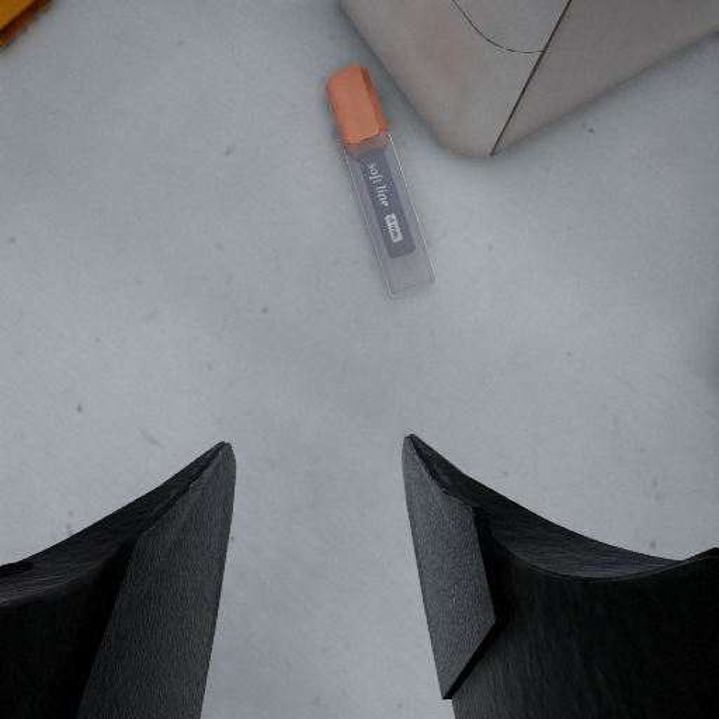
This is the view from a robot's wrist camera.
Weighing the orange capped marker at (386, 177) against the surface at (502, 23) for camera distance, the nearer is the surface at (502, 23).
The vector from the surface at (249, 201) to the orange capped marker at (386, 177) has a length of 7 cm.
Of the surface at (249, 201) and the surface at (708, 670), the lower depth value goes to the surface at (708, 670).
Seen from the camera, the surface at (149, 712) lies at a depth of 8 cm.
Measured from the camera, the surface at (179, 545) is 10 cm away.
